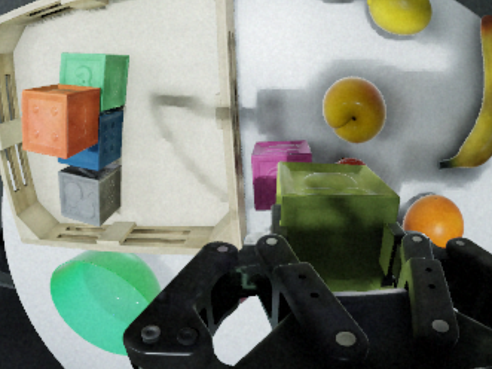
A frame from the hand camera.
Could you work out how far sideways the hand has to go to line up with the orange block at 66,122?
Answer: The left-right offset of the orange block at 66,122 with respect to the end effector is 0.192 meters left.
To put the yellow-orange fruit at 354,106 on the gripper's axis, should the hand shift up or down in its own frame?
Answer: To aim directly at the yellow-orange fruit at 354,106, the end effector must shift, in its own frame, up.
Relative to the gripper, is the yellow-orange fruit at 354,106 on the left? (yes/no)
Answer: No.
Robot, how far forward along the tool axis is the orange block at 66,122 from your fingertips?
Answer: In the gripper's forward direction, the gap from the tips to the orange block at 66,122 measures 0.065 meters.
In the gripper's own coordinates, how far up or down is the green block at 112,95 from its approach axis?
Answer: The vertical component of the green block at 112,95's offset from the gripper axis, in the wrist image, is 0.060 meters up.
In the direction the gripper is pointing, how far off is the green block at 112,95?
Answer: Measured along the approach axis, the fingertips are short of the green block at 112,95 by 0.145 meters.
